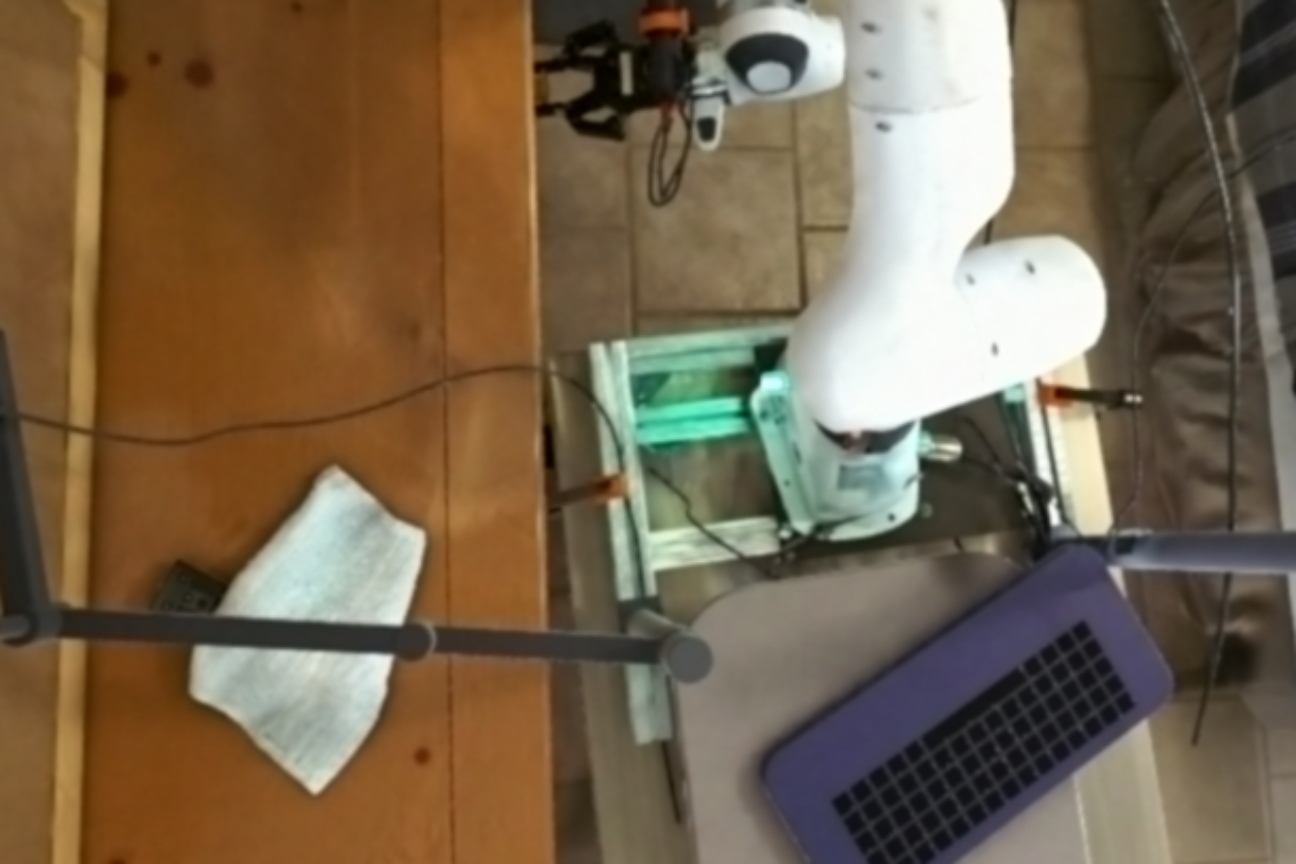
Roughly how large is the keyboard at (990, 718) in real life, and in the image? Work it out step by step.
Actual span: about 37.2 cm
Endpoints: (801, 850), (1136, 617)
Span in pixels = sqrt((1136 - 801)^2 + (850 - 617)^2) = 408 px
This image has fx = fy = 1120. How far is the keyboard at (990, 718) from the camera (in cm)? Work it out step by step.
Distance = focal length * actual span / span in pixels = 1120 * 37.2 / 408 = 102.1 cm
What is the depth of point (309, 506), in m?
0.969
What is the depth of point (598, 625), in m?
1.151
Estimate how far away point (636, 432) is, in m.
1.149
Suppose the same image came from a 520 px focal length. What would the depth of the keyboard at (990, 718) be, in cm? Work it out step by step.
Distance = focal length * actual span / span in pixels = 520 * 37.2 / 408 = 47.4 cm
